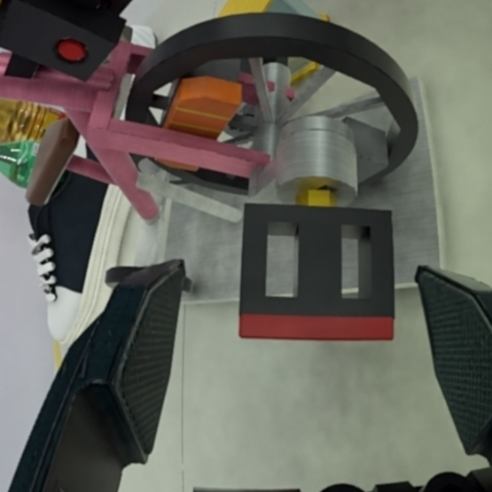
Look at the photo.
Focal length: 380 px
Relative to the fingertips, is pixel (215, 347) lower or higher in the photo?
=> Lower
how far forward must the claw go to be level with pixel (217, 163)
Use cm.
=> 6.4cm
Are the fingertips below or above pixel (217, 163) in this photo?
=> Below
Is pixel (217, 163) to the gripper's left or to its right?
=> Left
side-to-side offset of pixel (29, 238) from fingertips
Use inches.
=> Left by 11.7in
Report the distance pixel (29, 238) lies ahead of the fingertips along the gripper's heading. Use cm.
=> 26.2cm
